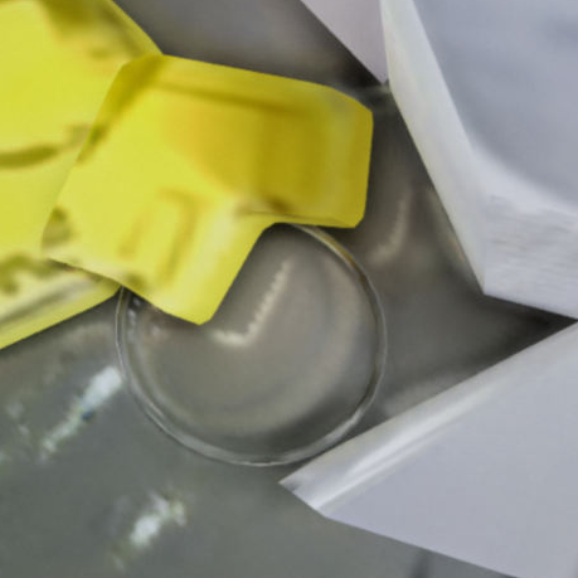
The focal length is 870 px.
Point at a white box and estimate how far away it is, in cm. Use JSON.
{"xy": [540, 74], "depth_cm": 14.5}
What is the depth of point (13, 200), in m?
0.22
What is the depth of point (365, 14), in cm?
21.3
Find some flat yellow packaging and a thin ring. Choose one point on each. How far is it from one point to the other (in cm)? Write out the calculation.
Flat yellow packaging: at (223, 169), depth: about 21.8 cm
Thin ring: at (369, 394), depth: about 21.7 cm
Gap across the image: about 6.7 cm
Depth gap = 21.8 - 21.7 = 0.1 cm
Total distance = sqrt(gap across the image^2 + depth gap^2) = sqrt(6.7^2 + 0.1^2) = 6.7 cm
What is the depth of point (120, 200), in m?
0.21
